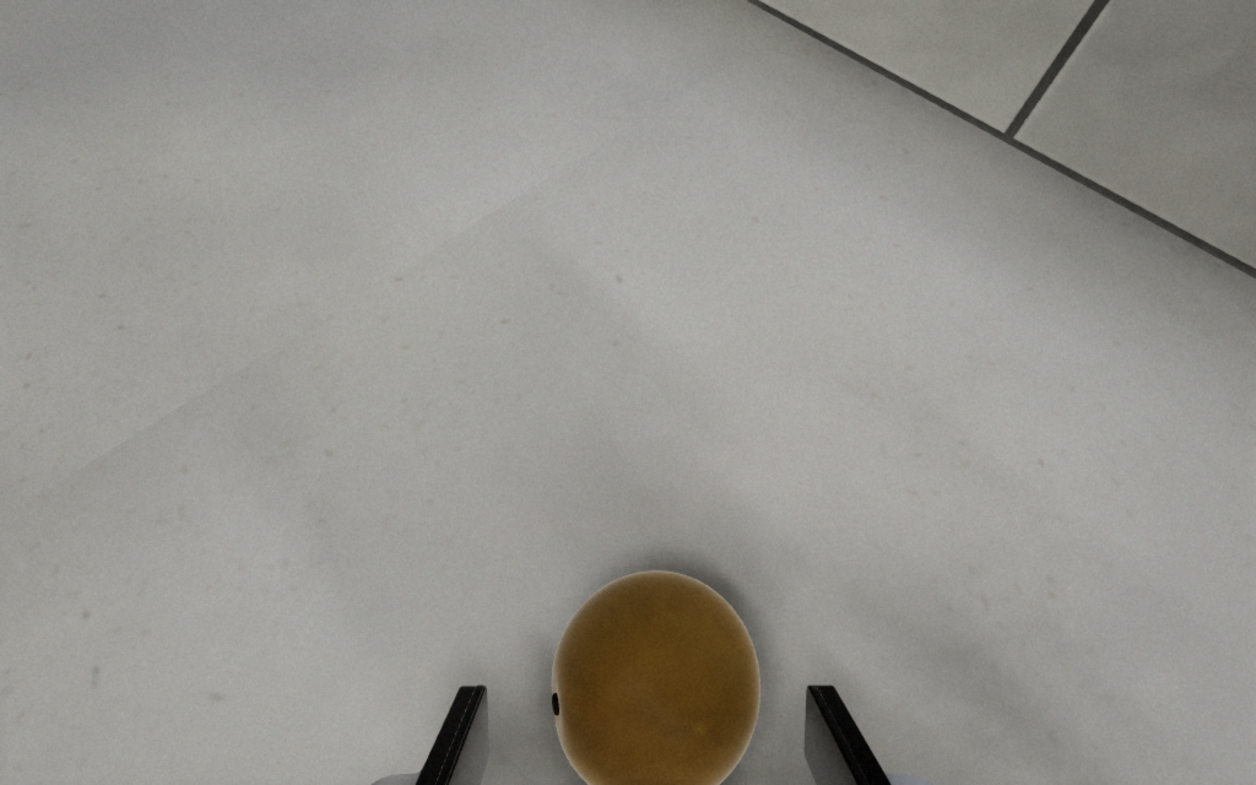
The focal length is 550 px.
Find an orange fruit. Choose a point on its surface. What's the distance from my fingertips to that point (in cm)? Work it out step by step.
Where the fingertips would meet: pixel (646, 685), depth ≈ 16.3 cm
Orange fruit: pixel (637, 670), depth ≈ 13.9 cm
Forward = object depth - fingertip depth = 13.9 - 16.3 = -2.4 cm
Right of the fingertips ≈ -0.3 cm
Down from the fingertips ≈ -1.7 cm
Total distance = √(forward² + right² + down²) = √((-2.4)² + (-0.3)² + (-1.7)²) = 3.0 cm
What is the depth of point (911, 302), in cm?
26.4
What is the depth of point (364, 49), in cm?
35.9
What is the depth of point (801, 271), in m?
0.273
